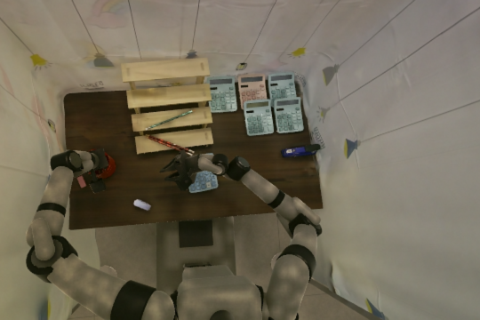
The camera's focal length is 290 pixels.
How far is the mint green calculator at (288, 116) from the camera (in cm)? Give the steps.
True size ≈ 15.5 cm
Opposite edges: (286, 97), (290, 132)
Apparent size = √((290 - 286)² + (132 - 97)²) = 35 px
Depth = focal length · true size / apparent size = 290 · 15.5 / 35 = 128.4 cm
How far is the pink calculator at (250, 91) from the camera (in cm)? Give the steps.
True size ≈ 12.2 cm
Opposite edges: (239, 92), (265, 90)
Apparent size = √((265 - 239)² + (92 - 90)²) = 26 px
Depth = focal length · true size / apparent size = 290 · 12.2 / 26 = 136.1 cm
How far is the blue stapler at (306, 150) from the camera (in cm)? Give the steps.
True size ≈ 16.6 cm
Opposite edges: (281, 155), (320, 148)
Apparent size = √((320 - 281)² + (155 - 148)²) = 40 px
Depth = focal length · true size / apparent size = 290 · 16.6 / 40 = 120.3 cm
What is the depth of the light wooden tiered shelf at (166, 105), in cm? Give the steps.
True size ≈ 27.6 cm
Opposite edges: (132, 108), (206, 103)
Apparent size = √((206 - 132)² + (108 - 103)²) = 74 px
Depth = focal length · true size / apparent size = 290 · 27.6 / 74 = 108.2 cm
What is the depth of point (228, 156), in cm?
124.4
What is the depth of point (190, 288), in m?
0.669
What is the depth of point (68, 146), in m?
1.165
